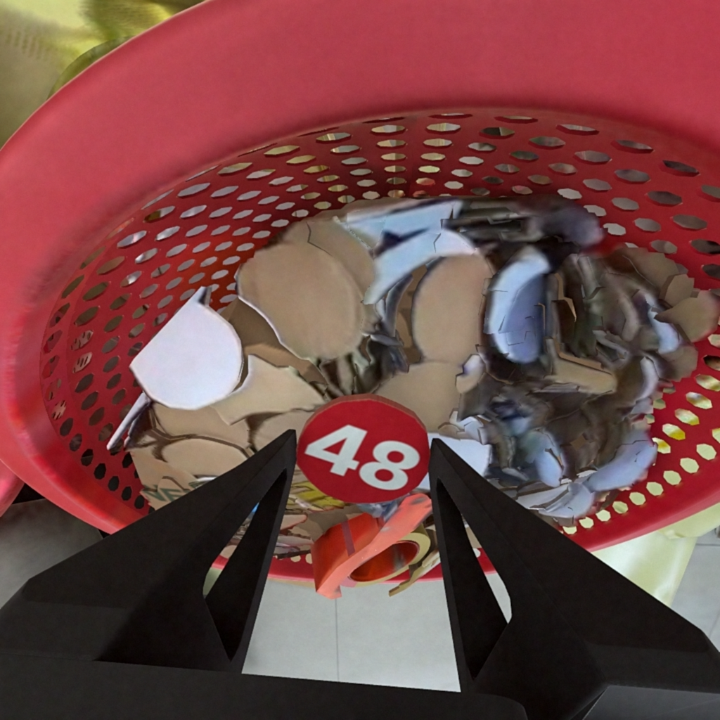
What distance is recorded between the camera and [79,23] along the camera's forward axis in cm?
20.3

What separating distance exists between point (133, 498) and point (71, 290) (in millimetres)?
189

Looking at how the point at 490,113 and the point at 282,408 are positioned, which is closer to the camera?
the point at 490,113

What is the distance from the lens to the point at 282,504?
9.9 centimetres

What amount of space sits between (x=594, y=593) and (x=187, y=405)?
0.165 meters

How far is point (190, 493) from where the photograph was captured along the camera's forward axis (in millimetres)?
65

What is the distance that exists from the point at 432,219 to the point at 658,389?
181 mm

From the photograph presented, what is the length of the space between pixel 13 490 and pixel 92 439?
0.125 metres

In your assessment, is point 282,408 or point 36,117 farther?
point 282,408

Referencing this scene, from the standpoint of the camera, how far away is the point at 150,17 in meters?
0.213

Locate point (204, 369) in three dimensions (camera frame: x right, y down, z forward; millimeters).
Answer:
(-79, 5, 142)

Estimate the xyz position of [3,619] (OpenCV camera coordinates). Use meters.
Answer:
(-0.046, 0.034, 0.036)

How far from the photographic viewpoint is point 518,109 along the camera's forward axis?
62 mm

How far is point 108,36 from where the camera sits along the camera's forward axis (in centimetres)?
22.2

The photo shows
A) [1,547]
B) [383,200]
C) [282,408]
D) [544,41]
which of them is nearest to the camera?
[544,41]

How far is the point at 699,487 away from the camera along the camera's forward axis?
18.9cm

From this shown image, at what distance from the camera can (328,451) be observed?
11.4 cm
